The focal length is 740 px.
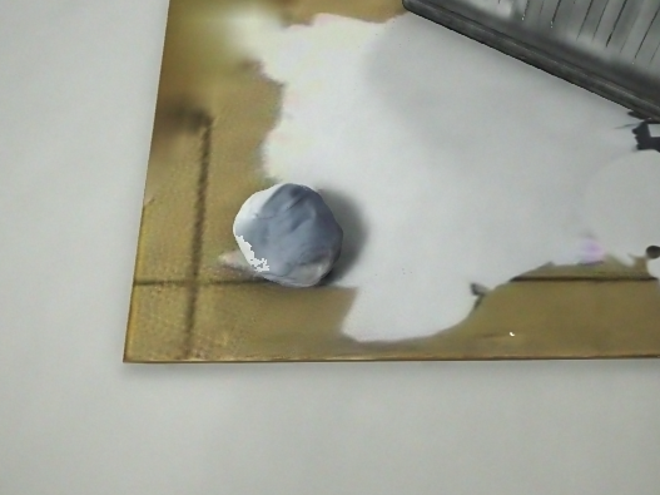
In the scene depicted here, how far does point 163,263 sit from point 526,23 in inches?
6.04

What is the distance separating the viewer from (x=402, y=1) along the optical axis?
29.5 centimetres

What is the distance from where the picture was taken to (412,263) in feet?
0.787

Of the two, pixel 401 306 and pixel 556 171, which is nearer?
pixel 401 306

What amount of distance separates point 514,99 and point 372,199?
69mm

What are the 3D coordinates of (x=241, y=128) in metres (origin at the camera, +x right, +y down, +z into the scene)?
(-0.032, -0.043, 0.268)

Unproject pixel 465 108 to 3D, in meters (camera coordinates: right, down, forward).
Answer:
(0.050, -0.051, 0.271)

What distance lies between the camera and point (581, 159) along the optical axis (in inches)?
10.19

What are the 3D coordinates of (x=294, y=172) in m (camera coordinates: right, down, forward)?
(-0.012, -0.026, 0.258)

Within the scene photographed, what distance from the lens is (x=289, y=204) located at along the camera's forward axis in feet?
0.749

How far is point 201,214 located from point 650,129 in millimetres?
163

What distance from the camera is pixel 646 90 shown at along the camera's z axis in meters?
0.257

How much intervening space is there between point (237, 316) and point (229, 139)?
0.069 metres

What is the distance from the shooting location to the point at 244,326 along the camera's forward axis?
0.231 meters

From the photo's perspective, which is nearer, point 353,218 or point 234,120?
point 353,218

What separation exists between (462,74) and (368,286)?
0.316 ft

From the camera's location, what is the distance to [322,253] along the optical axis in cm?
22.5

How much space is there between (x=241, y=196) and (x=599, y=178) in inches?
4.88

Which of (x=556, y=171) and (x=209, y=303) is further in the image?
(x=556, y=171)

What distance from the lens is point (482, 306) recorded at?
23.2 centimetres

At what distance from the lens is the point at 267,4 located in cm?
29.8
